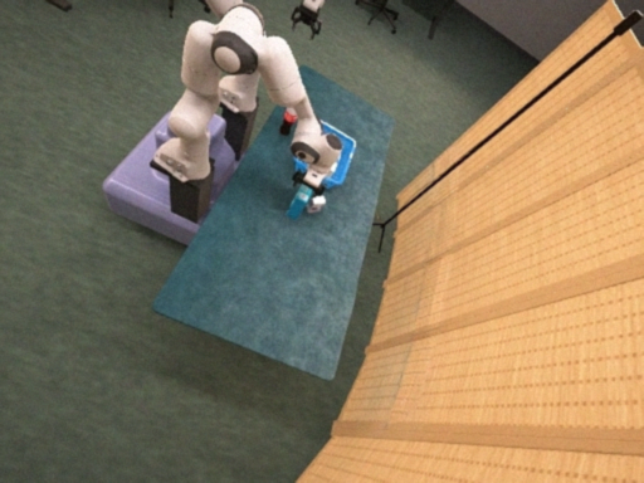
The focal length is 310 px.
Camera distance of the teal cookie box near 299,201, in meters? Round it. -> 1.4
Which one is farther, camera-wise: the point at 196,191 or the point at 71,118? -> point at 71,118
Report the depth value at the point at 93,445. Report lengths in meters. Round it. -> 1.4
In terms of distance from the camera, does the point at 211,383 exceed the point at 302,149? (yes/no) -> Yes
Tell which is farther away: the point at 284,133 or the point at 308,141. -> point at 284,133
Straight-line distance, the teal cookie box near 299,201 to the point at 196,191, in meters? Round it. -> 0.5
